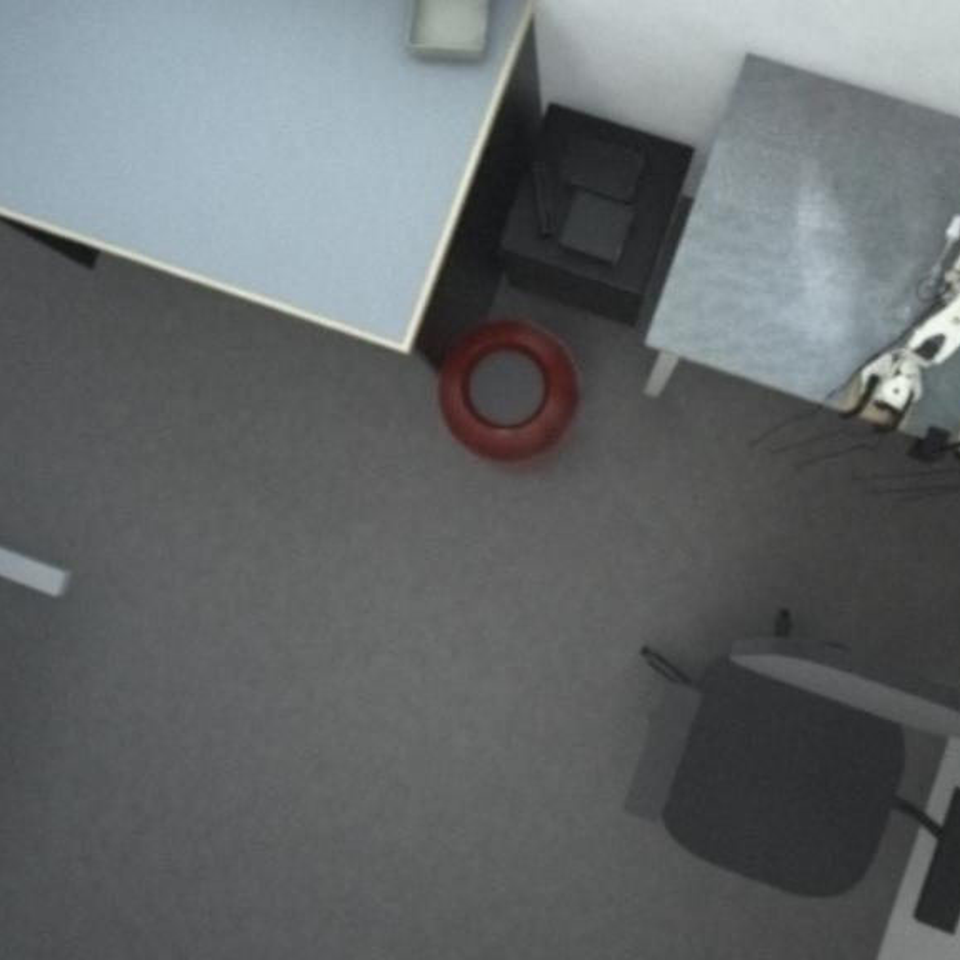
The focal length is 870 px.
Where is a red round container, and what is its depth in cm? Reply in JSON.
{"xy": [497, 389], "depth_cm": 193.1}
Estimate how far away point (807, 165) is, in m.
1.675
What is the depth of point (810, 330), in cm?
165.5
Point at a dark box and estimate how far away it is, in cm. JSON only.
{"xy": [614, 219], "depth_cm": 205.6}
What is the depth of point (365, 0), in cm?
174.3
